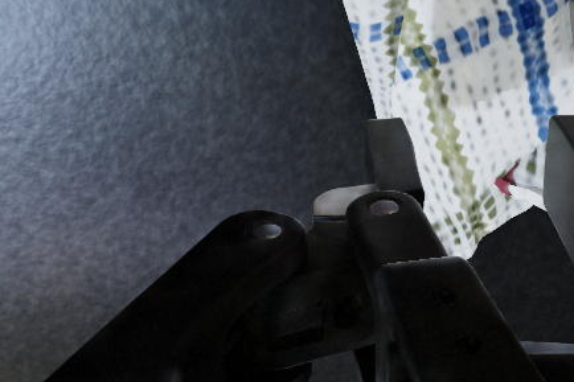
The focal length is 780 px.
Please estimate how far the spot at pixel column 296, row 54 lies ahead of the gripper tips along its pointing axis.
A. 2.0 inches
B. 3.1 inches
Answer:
B
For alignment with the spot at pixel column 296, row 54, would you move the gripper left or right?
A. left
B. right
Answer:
A
